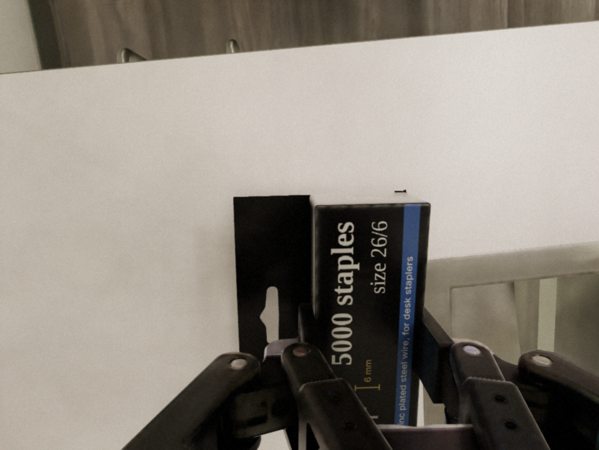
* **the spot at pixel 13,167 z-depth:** 20 cm.
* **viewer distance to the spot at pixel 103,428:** 24 cm.
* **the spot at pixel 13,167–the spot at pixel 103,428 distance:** 16 cm.
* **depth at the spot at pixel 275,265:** 17 cm.
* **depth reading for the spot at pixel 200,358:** 23 cm.
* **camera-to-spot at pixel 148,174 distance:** 21 cm.
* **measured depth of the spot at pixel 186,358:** 23 cm.
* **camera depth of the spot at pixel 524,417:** 9 cm.
